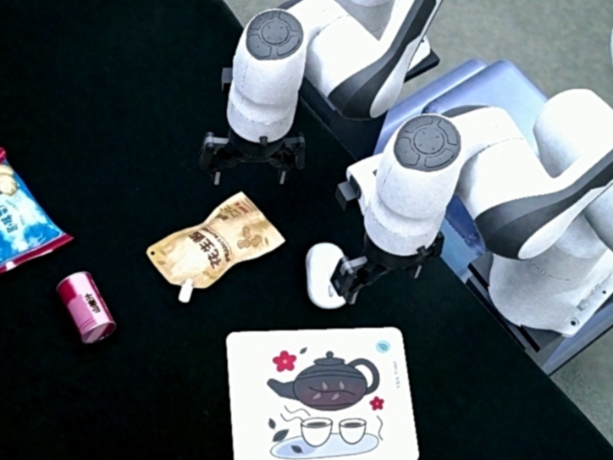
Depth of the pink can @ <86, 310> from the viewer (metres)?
1.67 metres.
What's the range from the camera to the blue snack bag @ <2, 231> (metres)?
1.72 metres.
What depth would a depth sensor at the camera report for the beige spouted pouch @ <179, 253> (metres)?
1.77 metres.
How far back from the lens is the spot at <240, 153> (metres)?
1.62 metres.
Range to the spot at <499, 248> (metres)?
1.28 metres.
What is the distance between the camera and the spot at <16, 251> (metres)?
1.73 metres.
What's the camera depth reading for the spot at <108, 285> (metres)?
1.74 metres.
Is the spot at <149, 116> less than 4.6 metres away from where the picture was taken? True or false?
True.
